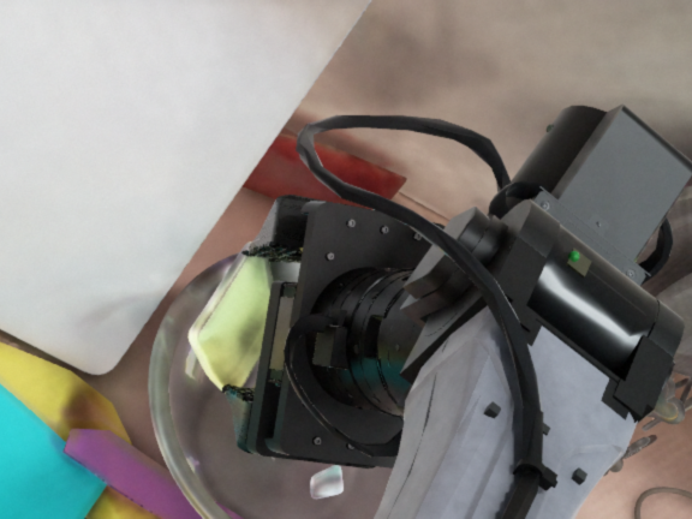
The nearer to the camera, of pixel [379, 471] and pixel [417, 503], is pixel [417, 503].
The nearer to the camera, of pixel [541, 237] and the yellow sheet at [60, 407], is pixel [541, 237].
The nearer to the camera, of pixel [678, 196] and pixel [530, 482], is pixel [530, 482].
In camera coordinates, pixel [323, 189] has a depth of 1.101 m.
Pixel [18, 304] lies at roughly 0.986 m from the camera.
